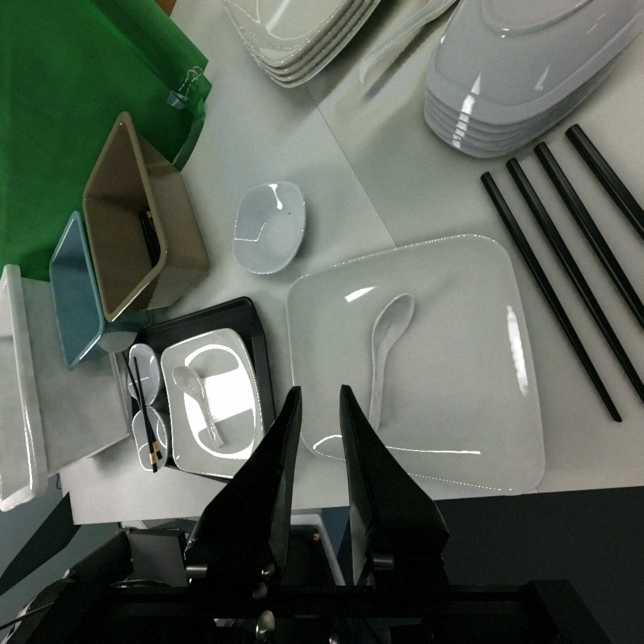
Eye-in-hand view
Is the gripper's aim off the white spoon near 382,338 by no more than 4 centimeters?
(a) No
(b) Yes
a
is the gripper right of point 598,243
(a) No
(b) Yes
a
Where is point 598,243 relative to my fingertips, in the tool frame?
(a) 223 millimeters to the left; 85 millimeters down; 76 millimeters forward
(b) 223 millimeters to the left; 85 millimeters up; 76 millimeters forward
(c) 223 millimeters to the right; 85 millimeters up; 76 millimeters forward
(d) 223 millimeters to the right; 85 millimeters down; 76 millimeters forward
c
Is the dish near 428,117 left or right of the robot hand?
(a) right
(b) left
a
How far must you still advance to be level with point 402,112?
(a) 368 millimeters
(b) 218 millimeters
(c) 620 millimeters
b
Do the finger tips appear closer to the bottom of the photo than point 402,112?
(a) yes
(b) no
a
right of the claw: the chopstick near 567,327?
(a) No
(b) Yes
b
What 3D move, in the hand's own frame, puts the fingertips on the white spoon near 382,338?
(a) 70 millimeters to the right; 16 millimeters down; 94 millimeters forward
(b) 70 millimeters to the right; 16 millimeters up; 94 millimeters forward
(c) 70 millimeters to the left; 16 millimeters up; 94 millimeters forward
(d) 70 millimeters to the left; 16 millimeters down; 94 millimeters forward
a
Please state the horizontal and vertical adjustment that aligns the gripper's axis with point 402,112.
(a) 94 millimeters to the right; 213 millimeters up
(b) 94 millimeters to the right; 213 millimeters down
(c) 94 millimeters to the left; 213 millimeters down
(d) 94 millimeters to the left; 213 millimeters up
a
